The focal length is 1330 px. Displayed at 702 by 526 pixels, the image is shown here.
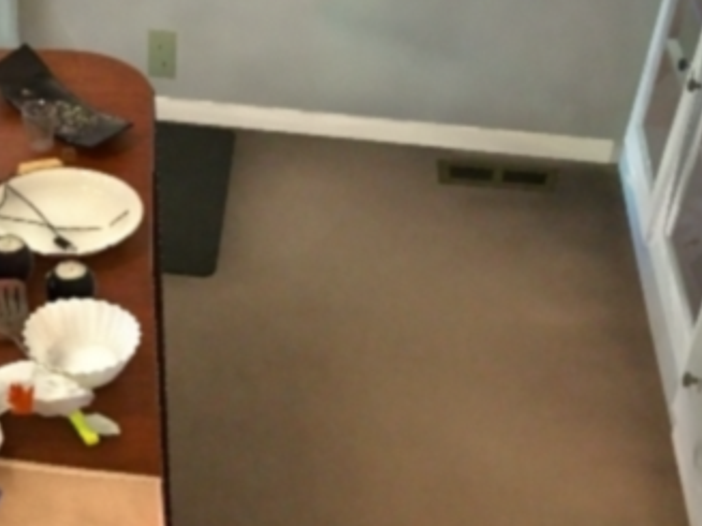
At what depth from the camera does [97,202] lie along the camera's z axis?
1.916 m

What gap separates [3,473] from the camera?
4.763 feet

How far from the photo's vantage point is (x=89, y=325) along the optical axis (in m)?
1.658

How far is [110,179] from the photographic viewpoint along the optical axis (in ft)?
6.325

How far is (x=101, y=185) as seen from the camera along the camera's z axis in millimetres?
1928

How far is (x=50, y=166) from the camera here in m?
1.970

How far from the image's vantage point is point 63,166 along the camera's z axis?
1.977 meters

